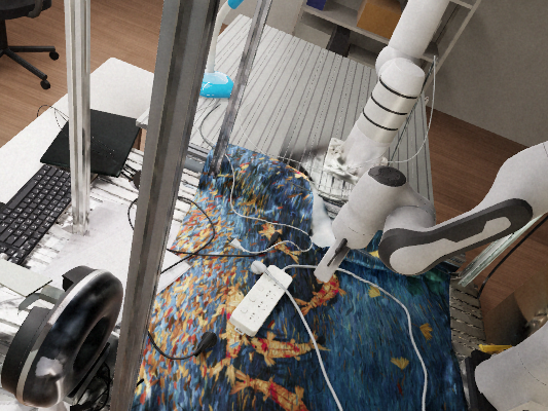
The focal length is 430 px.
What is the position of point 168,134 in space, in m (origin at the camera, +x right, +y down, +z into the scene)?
(-0.087, -0.058, 0.352)

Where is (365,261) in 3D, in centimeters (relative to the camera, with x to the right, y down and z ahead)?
(26.7, 16.4, 127.3)

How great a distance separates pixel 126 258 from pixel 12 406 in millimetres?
388

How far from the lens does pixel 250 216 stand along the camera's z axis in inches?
51.90

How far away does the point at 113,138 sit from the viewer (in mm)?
1357

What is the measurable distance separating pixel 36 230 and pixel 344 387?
32.72 inches

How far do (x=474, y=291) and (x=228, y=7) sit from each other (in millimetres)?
1224

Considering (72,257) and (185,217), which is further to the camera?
(185,217)

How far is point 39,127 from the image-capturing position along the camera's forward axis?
132.7 centimetres

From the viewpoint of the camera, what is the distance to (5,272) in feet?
2.324

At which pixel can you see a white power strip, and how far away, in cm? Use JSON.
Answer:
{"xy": [265, 294], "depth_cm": 109.6}

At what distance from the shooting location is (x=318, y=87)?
75.47 inches

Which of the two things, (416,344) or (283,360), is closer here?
(283,360)

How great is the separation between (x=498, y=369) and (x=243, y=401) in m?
0.613

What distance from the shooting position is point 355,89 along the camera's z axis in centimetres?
202.1

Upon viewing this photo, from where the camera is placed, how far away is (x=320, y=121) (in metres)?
1.712

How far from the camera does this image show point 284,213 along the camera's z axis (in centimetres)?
133.3

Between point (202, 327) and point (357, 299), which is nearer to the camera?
point (202, 327)
